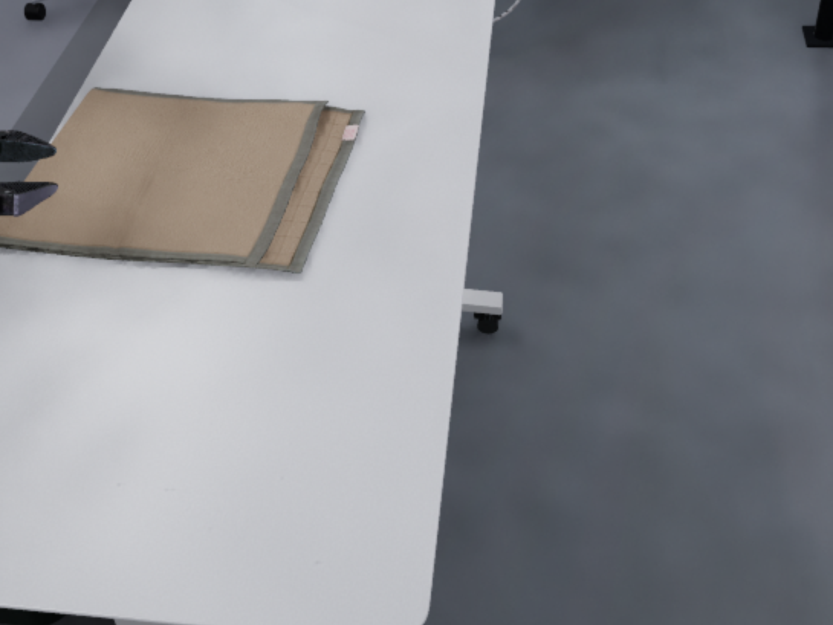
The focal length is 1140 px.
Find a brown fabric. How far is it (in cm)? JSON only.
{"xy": [228, 158], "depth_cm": 151.4}
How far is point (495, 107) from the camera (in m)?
2.90
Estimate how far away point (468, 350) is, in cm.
226.8
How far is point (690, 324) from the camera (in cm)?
227.4
